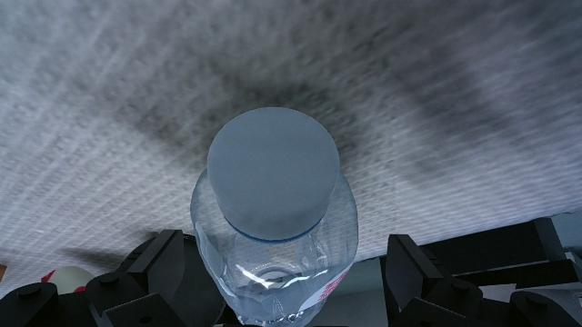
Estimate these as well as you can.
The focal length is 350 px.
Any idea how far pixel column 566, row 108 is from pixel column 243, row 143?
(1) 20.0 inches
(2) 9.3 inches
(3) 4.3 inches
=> 3
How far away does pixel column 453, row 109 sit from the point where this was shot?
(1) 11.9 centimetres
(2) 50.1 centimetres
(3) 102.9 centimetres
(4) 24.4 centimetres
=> 1
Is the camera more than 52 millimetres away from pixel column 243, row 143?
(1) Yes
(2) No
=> 1
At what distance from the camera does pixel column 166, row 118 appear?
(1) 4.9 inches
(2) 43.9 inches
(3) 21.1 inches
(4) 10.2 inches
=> 1
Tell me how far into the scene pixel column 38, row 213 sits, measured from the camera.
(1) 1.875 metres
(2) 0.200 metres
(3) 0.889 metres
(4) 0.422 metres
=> 2
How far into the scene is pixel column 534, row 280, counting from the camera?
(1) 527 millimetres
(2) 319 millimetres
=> 2
